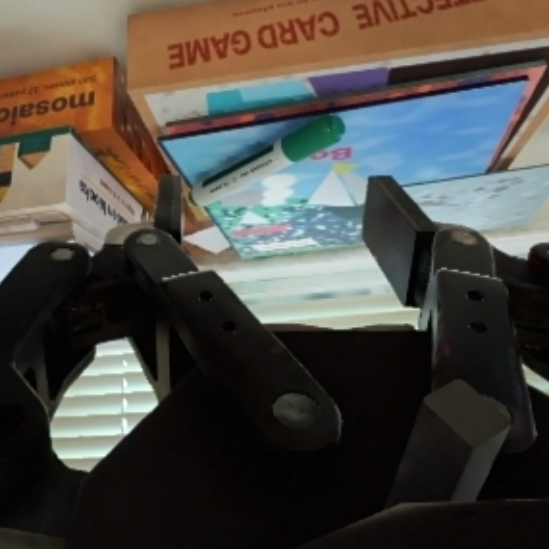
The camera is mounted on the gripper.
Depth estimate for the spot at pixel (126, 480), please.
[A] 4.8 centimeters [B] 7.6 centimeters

[B]

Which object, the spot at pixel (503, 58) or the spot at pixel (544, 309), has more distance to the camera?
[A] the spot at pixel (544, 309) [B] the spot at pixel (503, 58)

[B]

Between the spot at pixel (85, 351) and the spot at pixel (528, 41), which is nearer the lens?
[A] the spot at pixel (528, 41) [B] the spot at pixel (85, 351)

[B]

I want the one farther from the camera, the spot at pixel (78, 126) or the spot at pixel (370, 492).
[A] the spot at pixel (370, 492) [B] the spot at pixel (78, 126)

[B]

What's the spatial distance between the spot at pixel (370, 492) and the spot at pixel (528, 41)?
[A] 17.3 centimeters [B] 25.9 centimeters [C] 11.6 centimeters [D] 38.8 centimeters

[B]

